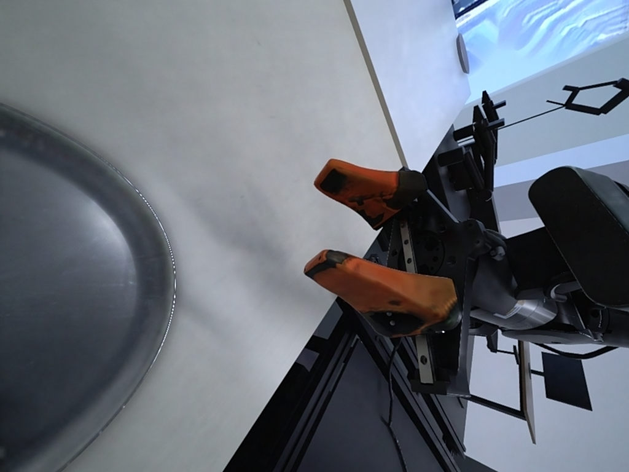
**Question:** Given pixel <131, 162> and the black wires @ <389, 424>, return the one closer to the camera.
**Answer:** pixel <131, 162>

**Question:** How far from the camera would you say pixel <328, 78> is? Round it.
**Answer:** roughly 42 centimeters

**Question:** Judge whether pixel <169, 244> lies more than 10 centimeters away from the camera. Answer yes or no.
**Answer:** yes

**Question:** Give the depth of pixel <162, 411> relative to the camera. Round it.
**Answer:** roughly 20 centimeters

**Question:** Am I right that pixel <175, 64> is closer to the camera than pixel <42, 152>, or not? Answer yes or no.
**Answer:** no

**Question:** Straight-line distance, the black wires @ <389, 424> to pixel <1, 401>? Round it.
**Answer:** roughly 54 centimeters

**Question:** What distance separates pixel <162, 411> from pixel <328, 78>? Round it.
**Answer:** roughly 54 centimeters

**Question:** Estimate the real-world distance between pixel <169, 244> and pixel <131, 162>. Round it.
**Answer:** roughly 8 centimeters

